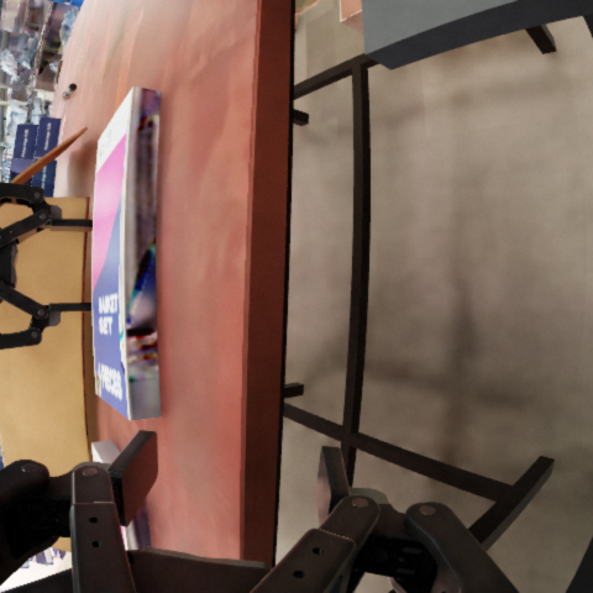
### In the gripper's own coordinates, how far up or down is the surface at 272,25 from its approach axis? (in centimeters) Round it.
19 cm up

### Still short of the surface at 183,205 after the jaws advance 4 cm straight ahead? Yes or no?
yes

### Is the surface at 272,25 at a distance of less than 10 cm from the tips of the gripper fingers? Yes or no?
no

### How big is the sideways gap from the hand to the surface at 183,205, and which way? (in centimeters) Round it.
4 cm to the left

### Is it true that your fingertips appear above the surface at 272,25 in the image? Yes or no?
no

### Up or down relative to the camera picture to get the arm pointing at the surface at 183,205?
up

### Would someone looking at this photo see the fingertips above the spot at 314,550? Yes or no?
yes

